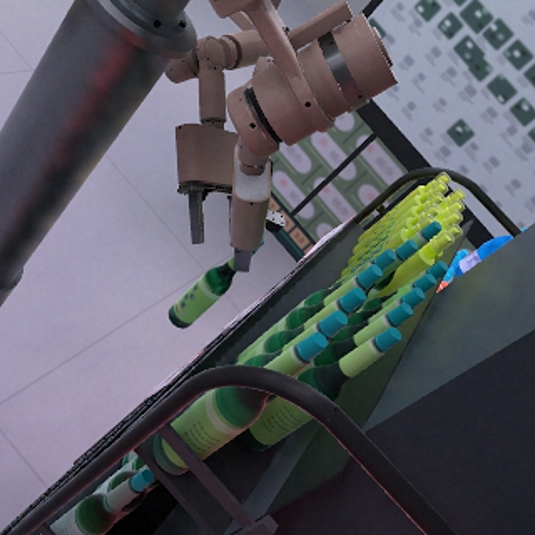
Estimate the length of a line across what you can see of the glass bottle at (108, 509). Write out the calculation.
Real size ≈ 4.0 cm
Opposite edges: (95, 493), (116, 519)
Apparent size = √((116 - 95)² + (519 - 493)²) = 33 px
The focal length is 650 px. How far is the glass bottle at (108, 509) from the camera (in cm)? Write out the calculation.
Distance from the camera = focal length × real size / apparent size = 650 × 4.0 / 33 = 78.8 cm
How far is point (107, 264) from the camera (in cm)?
260.5
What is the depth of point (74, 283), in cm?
244.0
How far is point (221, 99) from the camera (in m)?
1.107
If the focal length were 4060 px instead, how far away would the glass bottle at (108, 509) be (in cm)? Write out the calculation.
Distance from the camera = focal length × real size / apparent size = 4060 × 4.0 / 33 = 492.1 cm
